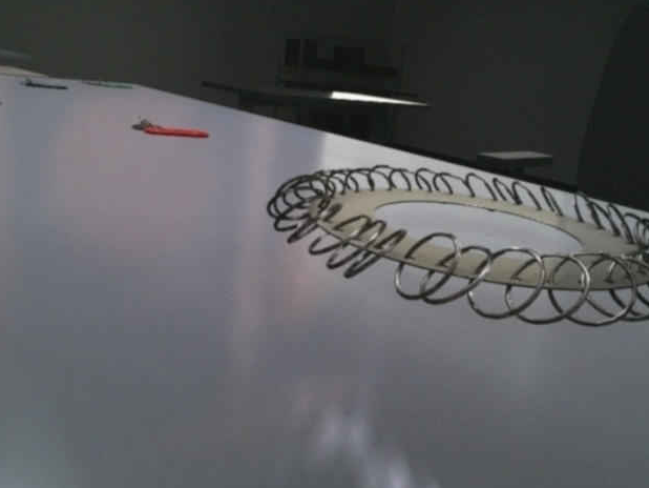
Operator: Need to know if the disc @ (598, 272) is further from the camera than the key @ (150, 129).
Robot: No
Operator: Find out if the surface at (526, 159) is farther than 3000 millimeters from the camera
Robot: No
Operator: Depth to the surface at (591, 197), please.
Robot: 1501 millimeters
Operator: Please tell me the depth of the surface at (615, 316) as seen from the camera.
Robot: 167 millimeters
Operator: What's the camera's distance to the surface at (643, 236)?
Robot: 221 millimeters
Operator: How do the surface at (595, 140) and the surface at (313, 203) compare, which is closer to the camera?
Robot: The surface at (313, 203)
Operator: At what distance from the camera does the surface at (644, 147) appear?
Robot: 1417 millimeters
